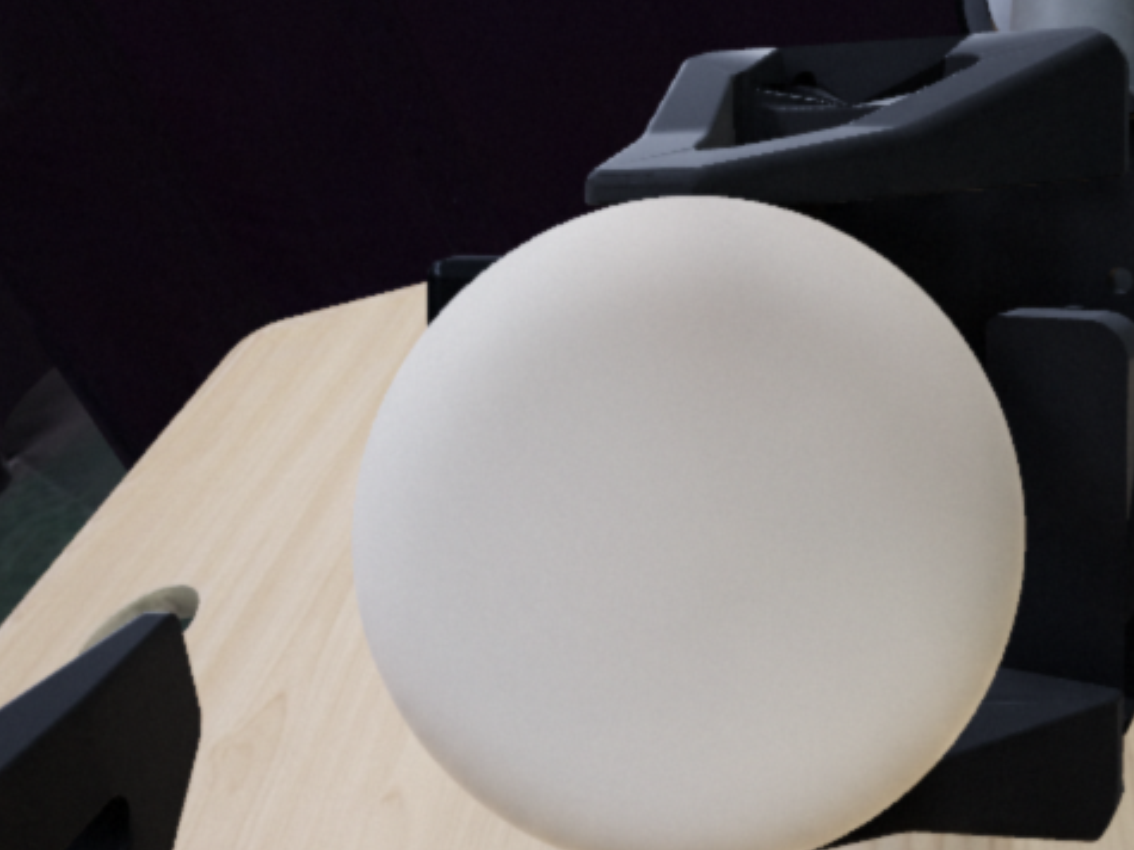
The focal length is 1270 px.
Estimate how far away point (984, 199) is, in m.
0.208
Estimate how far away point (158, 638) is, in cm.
10.5
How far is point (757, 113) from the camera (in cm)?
18.7
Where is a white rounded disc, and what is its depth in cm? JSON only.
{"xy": [648, 598], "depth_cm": 11.5}
